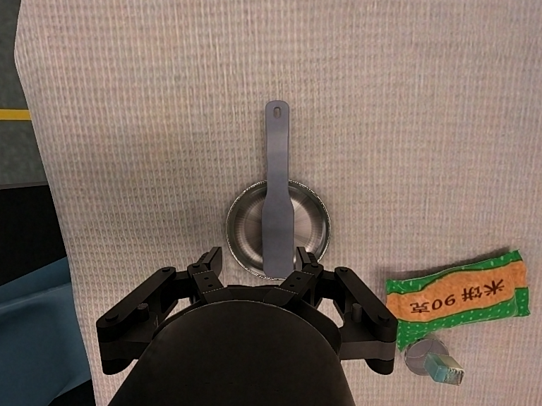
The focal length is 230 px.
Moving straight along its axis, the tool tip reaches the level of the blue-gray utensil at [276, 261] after 7.2 cm.
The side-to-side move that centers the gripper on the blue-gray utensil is 1.8 cm to the right.
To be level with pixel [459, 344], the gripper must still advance 10.4 cm.
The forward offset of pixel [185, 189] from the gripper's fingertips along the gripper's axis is 10.9 cm.
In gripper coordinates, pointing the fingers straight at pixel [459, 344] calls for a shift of 28.9 cm to the right and 18.1 cm down.
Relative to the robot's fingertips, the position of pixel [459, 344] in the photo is lower.
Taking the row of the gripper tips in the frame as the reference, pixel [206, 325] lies below it.
